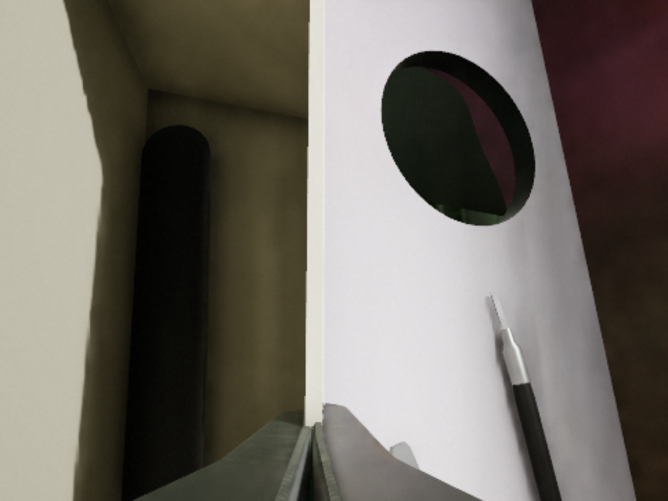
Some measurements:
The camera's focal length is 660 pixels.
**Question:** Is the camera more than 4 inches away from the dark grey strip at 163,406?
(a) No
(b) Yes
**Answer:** (b)

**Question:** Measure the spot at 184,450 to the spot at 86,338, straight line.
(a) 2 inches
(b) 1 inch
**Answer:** (a)

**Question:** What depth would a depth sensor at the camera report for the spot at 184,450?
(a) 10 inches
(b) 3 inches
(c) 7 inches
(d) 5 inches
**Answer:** (c)

